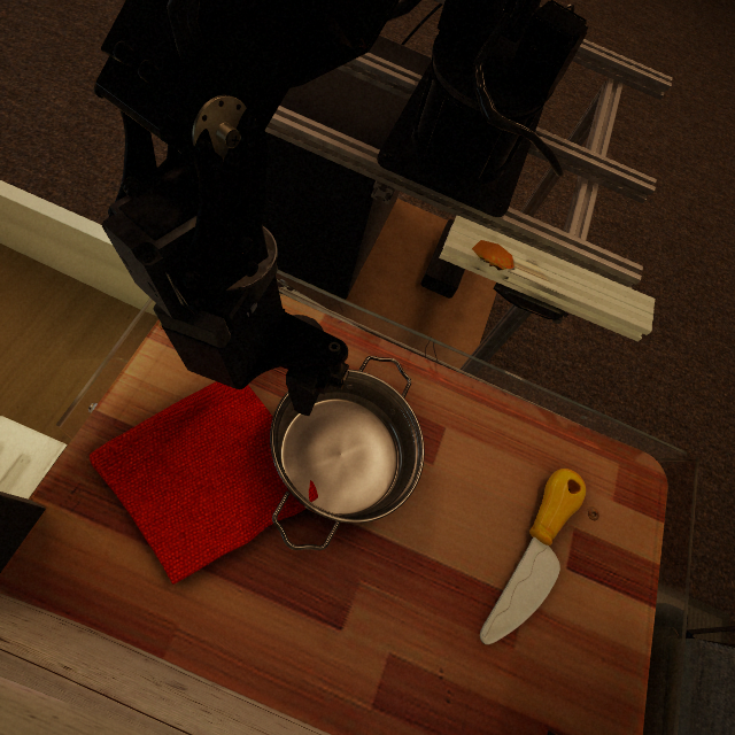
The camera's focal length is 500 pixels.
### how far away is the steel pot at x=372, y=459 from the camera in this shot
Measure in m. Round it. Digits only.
0.34

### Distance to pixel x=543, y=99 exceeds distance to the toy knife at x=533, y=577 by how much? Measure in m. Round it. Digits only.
0.05

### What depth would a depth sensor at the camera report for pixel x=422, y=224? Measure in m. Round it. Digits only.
0.91

